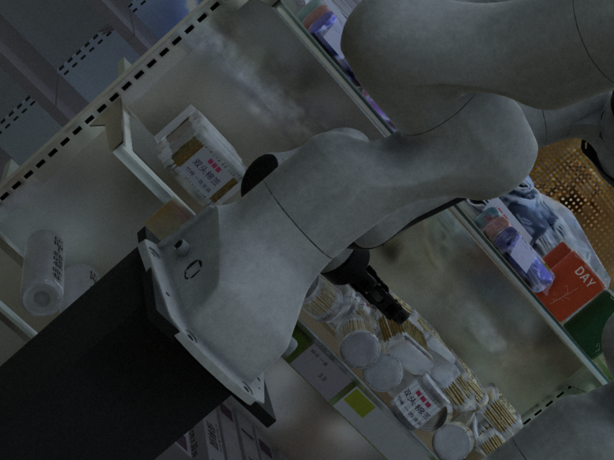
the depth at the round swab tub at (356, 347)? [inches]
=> 65.2 inches
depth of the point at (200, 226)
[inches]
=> 45.6 inches
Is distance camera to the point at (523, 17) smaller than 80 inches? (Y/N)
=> Y
